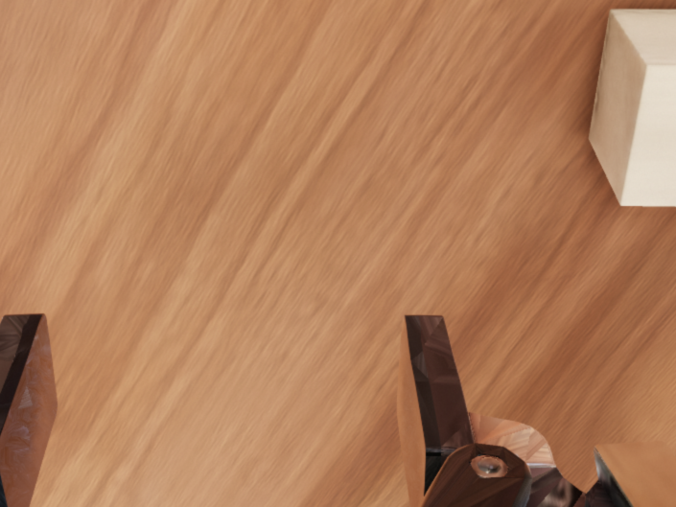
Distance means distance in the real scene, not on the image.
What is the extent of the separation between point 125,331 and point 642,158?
0.128 metres

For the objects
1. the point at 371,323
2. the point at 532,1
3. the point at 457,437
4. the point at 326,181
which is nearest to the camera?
the point at 457,437

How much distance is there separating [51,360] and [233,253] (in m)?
0.071

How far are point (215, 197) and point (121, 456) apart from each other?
8.4 cm

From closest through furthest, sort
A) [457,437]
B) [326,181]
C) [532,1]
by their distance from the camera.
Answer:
1. [457,437]
2. [532,1]
3. [326,181]

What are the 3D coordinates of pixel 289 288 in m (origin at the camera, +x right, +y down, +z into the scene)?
(-0.012, 0.008, 0.254)

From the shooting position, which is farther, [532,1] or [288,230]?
[288,230]

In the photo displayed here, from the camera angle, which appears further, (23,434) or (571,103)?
(571,103)

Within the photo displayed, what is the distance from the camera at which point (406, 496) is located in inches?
11.48

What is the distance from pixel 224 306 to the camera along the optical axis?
256 millimetres

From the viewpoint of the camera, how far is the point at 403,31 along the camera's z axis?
220mm

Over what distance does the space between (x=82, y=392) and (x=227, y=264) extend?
0.055 metres

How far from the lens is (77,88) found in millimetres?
225

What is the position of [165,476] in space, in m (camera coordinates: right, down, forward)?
(-0.047, 0.061, 0.285)

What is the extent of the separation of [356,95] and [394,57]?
11mm

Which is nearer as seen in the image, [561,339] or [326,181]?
[326,181]

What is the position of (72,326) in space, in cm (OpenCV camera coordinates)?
(-6.5, 1.8, 25.8)

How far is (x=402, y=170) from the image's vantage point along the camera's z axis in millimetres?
237

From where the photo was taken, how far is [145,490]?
0.288m

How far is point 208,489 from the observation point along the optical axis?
28.8 centimetres

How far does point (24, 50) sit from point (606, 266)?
0.460 feet

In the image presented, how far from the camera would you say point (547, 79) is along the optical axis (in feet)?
0.744

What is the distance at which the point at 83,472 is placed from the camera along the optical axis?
0.932 ft
